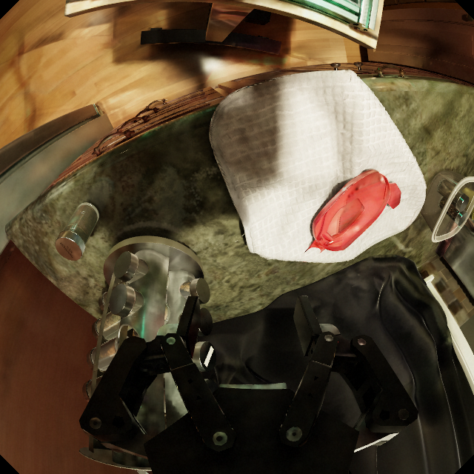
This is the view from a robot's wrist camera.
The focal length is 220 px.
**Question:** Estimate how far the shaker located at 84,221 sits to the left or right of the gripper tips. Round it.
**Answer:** 22cm left

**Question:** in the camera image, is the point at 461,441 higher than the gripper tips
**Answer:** No

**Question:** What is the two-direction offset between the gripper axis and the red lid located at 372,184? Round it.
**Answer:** 23cm right / 6cm up

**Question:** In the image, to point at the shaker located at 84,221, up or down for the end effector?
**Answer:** Up

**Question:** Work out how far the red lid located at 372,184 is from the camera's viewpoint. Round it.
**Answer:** Approximately 33cm

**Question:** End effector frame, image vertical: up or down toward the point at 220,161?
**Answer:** Up

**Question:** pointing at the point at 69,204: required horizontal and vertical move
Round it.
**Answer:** 28cm left / 4cm up

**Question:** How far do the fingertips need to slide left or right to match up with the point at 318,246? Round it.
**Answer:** 15cm right

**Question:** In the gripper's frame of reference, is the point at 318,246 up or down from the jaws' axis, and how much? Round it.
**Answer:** 6cm down

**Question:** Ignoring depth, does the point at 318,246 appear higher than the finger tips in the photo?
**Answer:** Yes

